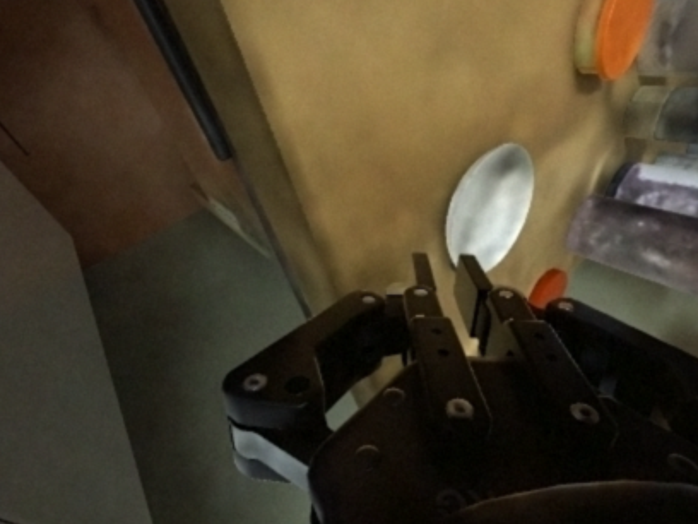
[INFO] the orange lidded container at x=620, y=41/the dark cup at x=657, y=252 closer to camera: the orange lidded container
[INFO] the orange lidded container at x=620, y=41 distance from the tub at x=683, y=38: 0.115 m
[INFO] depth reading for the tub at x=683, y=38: 0.320 m
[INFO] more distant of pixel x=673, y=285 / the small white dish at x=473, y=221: pixel x=673, y=285
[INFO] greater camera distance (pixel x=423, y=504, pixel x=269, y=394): pixel x=269, y=394
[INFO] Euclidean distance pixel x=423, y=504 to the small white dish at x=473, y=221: 0.252 m
